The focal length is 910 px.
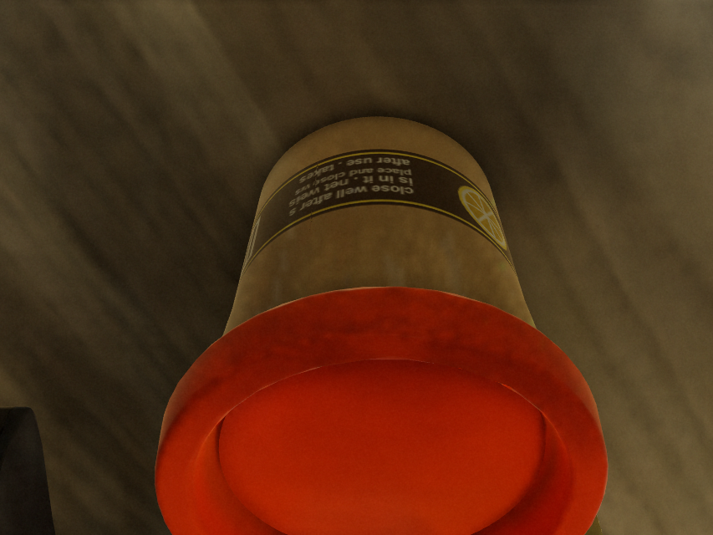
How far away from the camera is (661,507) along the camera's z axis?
0.191 meters

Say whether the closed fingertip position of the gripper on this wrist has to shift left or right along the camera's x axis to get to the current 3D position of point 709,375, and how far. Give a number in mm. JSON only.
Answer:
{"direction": "right", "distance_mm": 57}

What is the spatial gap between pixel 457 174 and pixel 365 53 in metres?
0.022

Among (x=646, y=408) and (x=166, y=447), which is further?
(x=646, y=408)

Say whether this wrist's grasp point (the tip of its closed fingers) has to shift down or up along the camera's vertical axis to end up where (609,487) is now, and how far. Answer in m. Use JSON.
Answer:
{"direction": "down", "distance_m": 0.028}

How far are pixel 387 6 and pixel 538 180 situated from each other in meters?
0.037

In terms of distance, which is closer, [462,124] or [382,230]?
[382,230]

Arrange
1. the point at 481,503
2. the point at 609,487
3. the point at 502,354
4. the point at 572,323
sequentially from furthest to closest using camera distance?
the point at 609,487, the point at 572,323, the point at 481,503, the point at 502,354

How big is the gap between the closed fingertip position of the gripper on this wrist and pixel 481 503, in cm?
1.3

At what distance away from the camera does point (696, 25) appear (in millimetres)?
126

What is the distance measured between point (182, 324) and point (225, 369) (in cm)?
7.2

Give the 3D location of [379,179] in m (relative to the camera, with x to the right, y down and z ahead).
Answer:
(0.003, -0.012, 0.119)

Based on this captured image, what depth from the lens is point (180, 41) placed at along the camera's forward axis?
128 millimetres

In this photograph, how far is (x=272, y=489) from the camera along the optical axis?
110 mm

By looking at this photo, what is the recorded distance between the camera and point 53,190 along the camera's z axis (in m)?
0.143

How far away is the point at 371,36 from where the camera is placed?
0.127 meters

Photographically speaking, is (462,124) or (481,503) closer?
(481,503)

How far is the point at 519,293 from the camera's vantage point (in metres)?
0.113

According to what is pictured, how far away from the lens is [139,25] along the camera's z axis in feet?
0.416

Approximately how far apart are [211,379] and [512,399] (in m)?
0.034

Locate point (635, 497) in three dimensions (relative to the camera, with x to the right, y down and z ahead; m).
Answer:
(0.059, 0.048, 0.189)

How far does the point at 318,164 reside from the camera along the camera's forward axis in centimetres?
12.6

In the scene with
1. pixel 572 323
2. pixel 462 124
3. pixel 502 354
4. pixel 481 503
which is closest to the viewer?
pixel 502 354

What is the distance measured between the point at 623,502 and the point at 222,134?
0.116m

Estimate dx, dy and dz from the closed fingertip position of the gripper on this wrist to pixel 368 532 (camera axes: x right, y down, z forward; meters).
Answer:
(-0.007, 0.016, 0.004)

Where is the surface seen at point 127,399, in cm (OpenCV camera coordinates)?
(-4.3, 2.5, 17.1)
